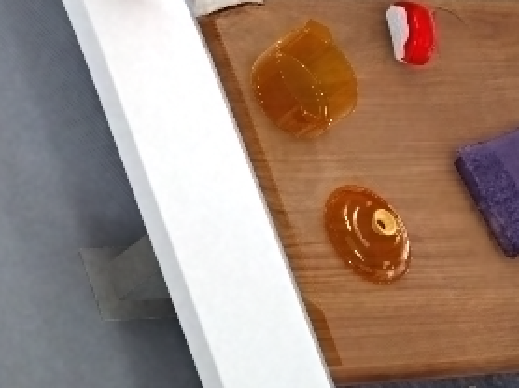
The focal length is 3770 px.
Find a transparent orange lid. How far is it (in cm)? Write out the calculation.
Position in the image: (364, 217)
Endpoints: (329, 196), (406, 273)
Size in the image = √((406 − 329)² + (273 − 196)²) = 109 px
Physical size ≈ 8.9 cm
Depth = focal length × physical size / size in the image = 3770 × 8.9 / 109 = 307.8 cm
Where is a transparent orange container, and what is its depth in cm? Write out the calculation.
Position in the image: (284, 81)
Endpoints: (276, 41), (332, 124)
Size in the image = √((332 − 276)² + (124 − 41)²) = 100 px
Physical size ≈ 8.2 cm
Depth = focal length × physical size / size in the image = 3770 × 8.2 / 100 = 309.1 cm
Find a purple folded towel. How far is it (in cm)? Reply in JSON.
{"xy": [518, 206], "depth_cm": 315.7}
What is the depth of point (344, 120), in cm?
310.8
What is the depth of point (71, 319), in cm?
281.3
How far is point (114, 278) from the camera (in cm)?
285.1
